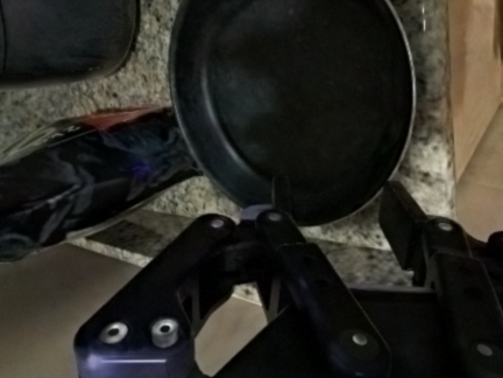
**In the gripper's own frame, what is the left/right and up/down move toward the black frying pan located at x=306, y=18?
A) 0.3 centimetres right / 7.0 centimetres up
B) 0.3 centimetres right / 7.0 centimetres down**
A

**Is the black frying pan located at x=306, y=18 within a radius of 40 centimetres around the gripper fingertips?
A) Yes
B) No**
A

